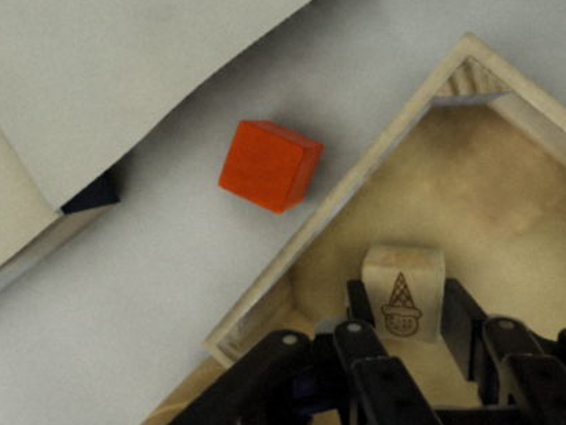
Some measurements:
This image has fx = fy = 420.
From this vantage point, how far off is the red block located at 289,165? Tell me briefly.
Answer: Estimated at 16.4 cm.
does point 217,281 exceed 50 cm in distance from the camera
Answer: No.
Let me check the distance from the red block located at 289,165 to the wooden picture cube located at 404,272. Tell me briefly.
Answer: Straight line: 5.9 cm.
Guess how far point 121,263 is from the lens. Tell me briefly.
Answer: 23.5 cm or so.
